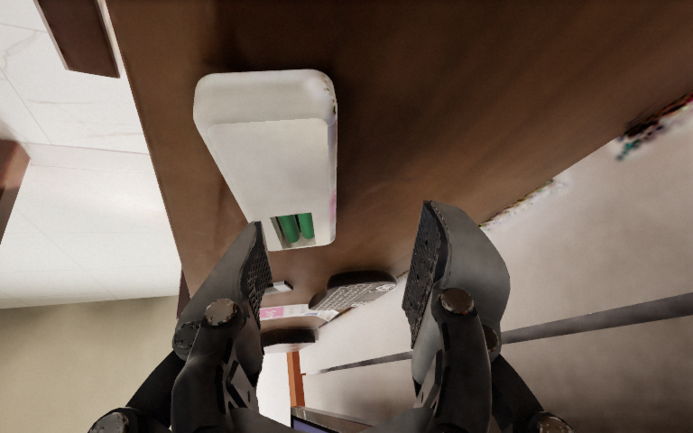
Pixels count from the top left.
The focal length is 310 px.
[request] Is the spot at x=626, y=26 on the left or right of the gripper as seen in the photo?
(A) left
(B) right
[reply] (B) right
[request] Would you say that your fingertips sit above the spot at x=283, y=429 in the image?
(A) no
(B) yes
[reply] (B) yes
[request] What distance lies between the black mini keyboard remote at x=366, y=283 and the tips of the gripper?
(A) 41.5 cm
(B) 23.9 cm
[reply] (B) 23.9 cm
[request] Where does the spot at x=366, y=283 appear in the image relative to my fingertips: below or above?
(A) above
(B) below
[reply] (B) below
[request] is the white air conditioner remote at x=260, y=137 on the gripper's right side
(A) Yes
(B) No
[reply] (B) No
